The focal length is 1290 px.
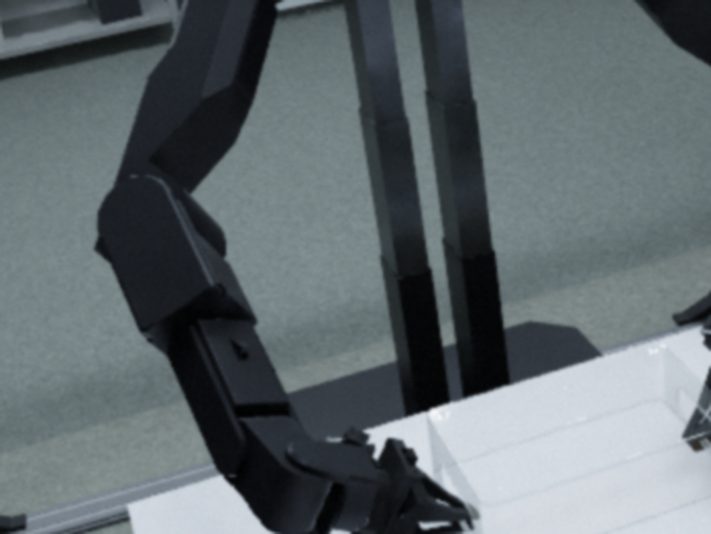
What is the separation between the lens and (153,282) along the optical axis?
3.954 feet

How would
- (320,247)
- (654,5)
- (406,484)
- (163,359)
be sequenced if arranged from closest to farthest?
(406,484)
(654,5)
(163,359)
(320,247)

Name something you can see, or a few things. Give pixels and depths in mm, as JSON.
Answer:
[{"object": "clear plastic bin", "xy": [538, 449], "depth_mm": 1143}]

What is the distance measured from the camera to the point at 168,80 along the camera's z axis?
133.2 cm

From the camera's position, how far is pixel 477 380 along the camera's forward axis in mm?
1871

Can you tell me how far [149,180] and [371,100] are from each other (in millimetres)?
463

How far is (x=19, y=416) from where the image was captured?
270.9cm

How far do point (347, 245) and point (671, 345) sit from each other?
5.694ft

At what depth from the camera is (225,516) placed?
4.359 ft

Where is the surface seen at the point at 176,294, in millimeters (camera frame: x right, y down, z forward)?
(-163, 25, 1191)

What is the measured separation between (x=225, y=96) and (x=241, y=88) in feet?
0.071

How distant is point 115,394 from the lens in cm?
272.8

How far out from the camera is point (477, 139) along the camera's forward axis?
1706 millimetres

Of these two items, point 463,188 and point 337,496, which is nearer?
point 337,496

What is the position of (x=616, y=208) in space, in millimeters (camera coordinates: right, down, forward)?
(634, -141, 3117)

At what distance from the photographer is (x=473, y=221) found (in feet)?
5.767

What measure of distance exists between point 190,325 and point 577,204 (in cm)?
208.9

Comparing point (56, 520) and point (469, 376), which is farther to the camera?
point (56, 520)
